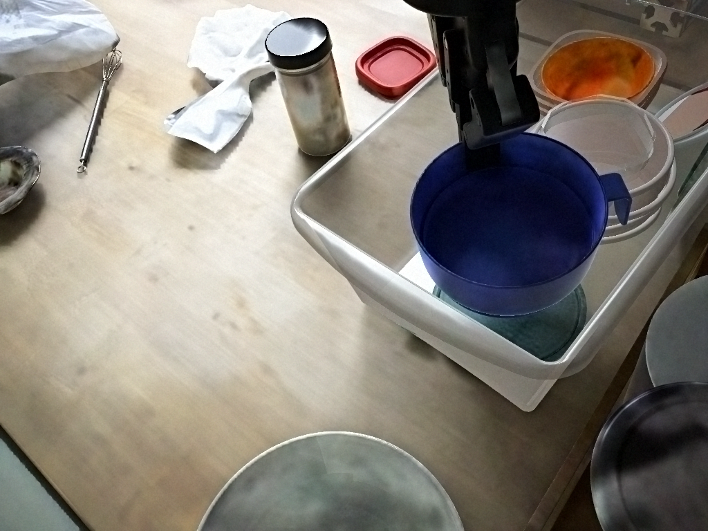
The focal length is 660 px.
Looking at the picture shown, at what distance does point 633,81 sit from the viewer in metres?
0.506

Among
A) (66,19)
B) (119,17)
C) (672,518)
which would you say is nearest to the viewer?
(672,518)

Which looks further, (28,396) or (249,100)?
(249,100)

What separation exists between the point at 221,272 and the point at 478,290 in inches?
9.22

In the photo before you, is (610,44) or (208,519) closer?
(208,519)

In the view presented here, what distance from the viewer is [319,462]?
1.233 feet

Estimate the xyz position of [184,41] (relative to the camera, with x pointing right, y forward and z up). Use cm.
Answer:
(-18.2, 71.4, 24.1)

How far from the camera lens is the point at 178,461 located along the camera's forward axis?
0.425 metres

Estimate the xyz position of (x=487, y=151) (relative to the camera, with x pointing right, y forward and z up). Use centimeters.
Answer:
(8.0, 39.7, 6.8)

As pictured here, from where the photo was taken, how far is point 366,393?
1.415 feet

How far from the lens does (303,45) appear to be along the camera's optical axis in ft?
1.616

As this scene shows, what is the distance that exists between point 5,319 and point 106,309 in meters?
0.084

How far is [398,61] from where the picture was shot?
623 millimetres

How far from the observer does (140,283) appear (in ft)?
1.707

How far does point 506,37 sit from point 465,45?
20 mm

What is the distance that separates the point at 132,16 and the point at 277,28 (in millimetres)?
336

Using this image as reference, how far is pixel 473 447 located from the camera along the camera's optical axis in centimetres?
39.9
